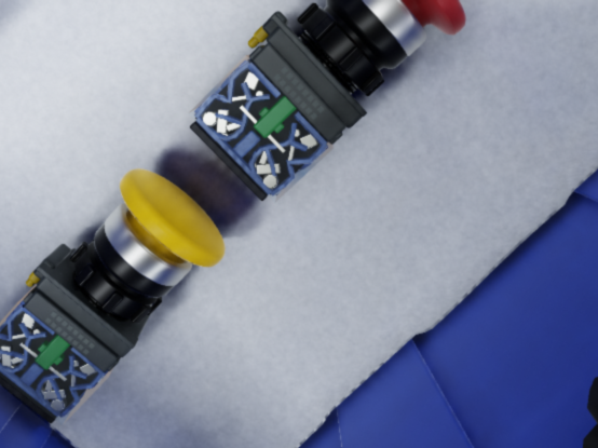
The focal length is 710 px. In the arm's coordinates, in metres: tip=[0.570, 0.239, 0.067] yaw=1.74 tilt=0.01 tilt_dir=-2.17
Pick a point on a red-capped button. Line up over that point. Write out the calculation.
Red-capped button: pixel (336, 51)
Going straight down, the gripper lands at: (280, 207)
Gap right in the picture ≈ 0.016 m
Gap up in the picture ≈ 0.050 m
Picture right, in the arm's axes = (cos(yaw), sin(yaw)) = (cos(1.74), sin(1.74)) = (-0.168, 0.986)
Picture up, in the arm's axes = (-sin(yaw), cos(yaw)) = (-0.986, -0.168)
Move = gap right * picture right + gap up * picture up = 0.016 * (-0.168, 0.986) + 0.050 * (-0.986, -0.168) = (-0.052, 0.007) m
Goal = tip + move = (0.570, 0.239) + (-0.052, 0.007) = (0.518, 0.246) m
Length of the move = sqrt((-0.052)^2 + 0.007^2) = 0.052 m
Lined up already (within 0.02 m)? 0.052 >= 0.02, so no
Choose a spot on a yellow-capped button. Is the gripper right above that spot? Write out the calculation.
Yellow-capped button: pixel (71, 355)
Going straight down, the gripper lands at: (280, 207)
Gap right in the picture ≈ -0.064 m
Gap up in the picture ≈ -0.040 m
Picture right, in the arm's axes = (cos(yaw), sin(yaw)) = (cos(1.74), sin(1.74)) = (-0.168, 0.986)
Picture up, in the arm's axes = (-sin(yaw), cos(yaw)) = (-0.986, -0.168)
Move = gap right * picture right + gap up * picture up = -0.064 * (-0.168, 0.986) + (-0.040) * (-0.986, -0.168) = (0.050, -0.056) m
Goal = tip + move = (0.570, 0.239) + (0.050, -0.056) = (0.620, 0.183) m
Length of the move = sqrt(0.050^2 + (-0.056)^2) = 0.075 m
Lined up (within 0.02 m)? 0.075 >= 0.02, so no
